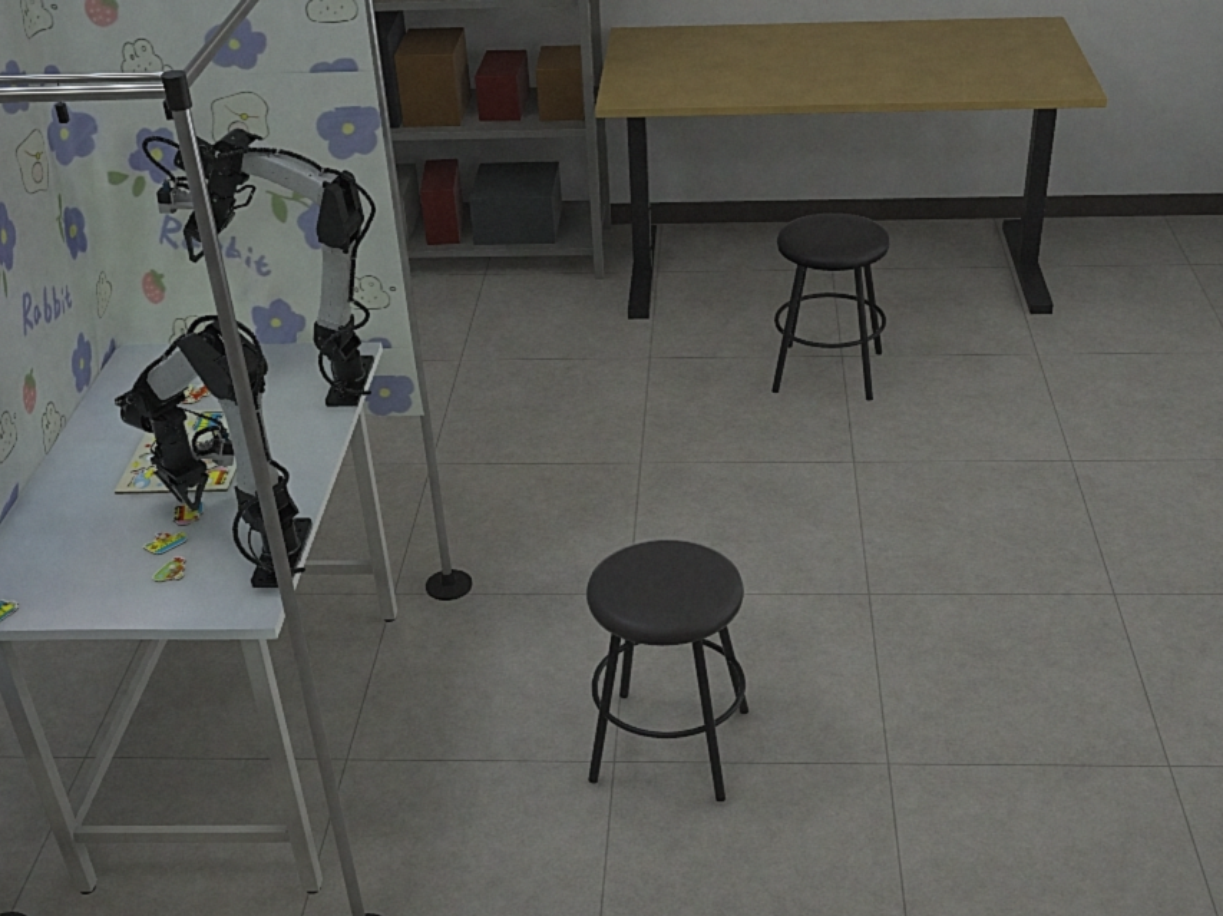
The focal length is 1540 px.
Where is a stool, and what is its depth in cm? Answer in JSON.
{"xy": [677, 592], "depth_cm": 312.9}
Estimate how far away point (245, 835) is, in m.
3.05
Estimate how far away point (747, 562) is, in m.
3.97
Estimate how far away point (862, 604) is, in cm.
381.6
